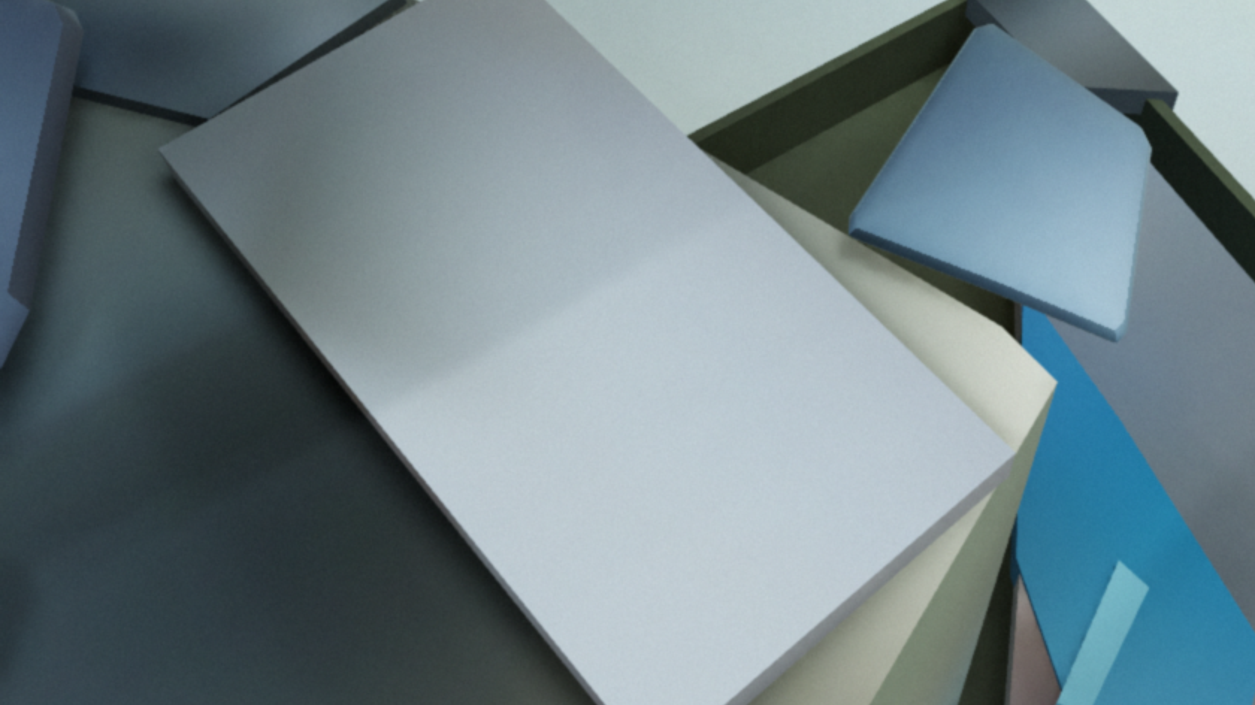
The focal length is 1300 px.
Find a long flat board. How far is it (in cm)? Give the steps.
Pixel: (507, 368)
Opposite edges: (406, 466), (746, 194)
Size in pixels = √((746 − 406)² + (466 − 194)²) = 435 px
True size ≈ 8.0 cm
Distance = focal length × true size ÷ size in pixels = 1300 × 8.0 ÷ 435 = 23.9 cm
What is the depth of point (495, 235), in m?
0.24
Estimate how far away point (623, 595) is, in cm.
20.1
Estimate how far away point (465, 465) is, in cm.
21.4
